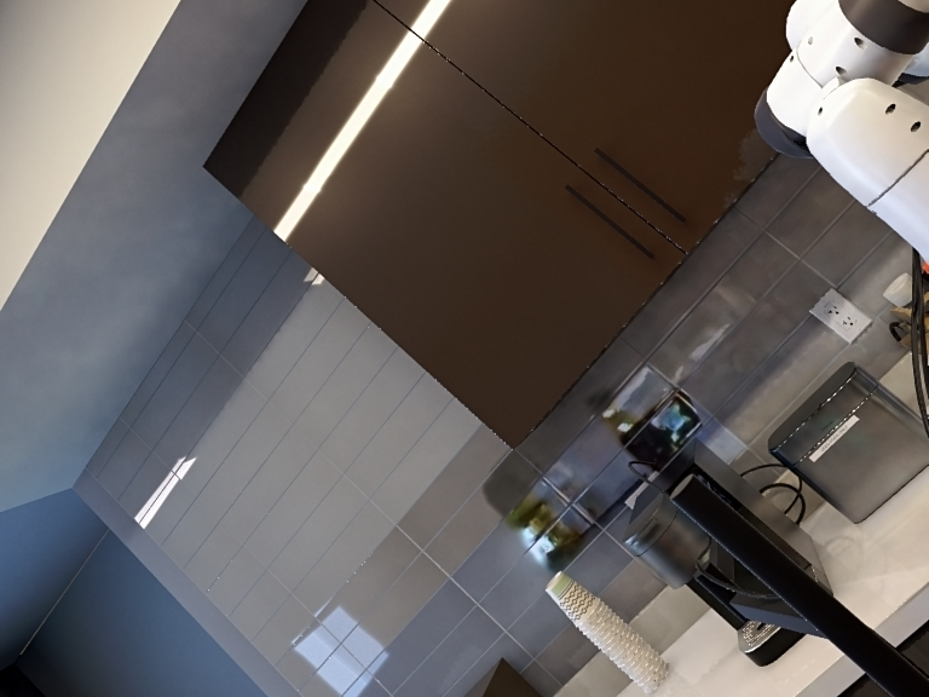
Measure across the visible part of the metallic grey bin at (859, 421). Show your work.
True size ≈ 24.4 cm
Edges: (815, 491), (896, 394)
Size in the image = √((896 − 815)² + (491 − 394)²) = 126 px
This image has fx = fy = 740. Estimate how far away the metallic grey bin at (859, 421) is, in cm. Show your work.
Depth = focal length × true size ÷ size in the image = 740 × 24.4 ÷ 126 = 143.3 cm
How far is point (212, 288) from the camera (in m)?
2.170
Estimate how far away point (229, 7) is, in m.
1.475
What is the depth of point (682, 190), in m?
1.441
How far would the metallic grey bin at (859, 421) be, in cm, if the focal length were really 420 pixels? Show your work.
Depth = focal length × true size ÷ size in the image = 420 × 24.4 ÷ 126 = 81.3 cm
